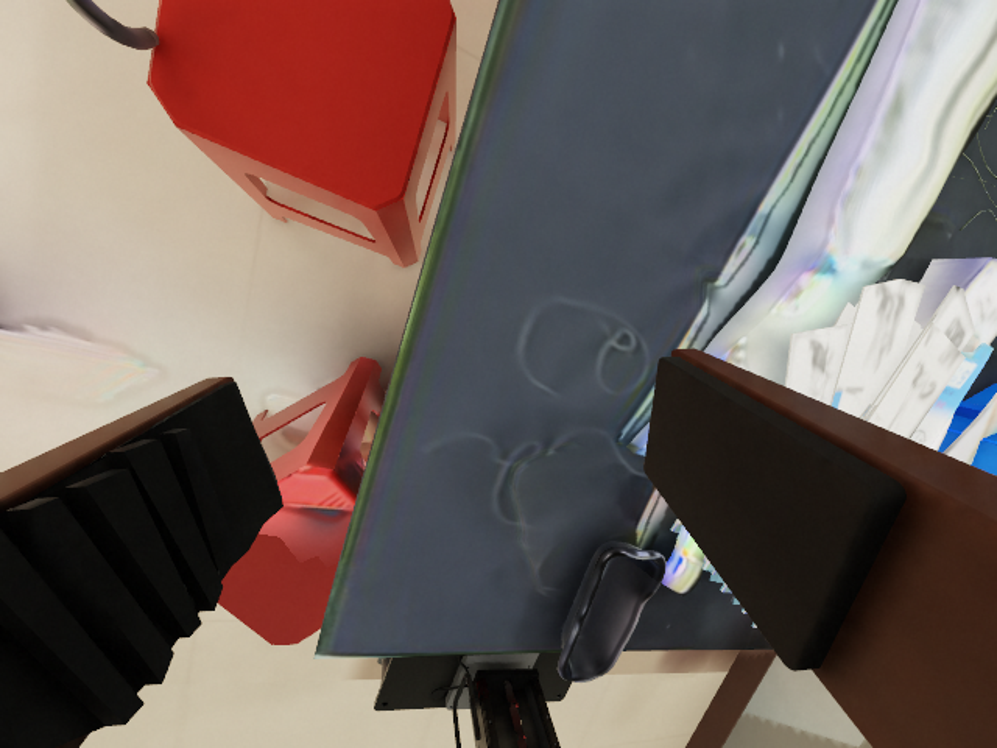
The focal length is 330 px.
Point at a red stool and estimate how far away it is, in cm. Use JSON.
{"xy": [292, 114], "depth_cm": 36.2}
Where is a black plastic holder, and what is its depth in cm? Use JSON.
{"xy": [594, 631], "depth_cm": 26.4}
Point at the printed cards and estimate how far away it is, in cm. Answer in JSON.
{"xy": [870, 356], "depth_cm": 20.7}
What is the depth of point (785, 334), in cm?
20.7
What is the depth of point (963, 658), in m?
0.025
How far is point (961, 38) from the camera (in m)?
0.182
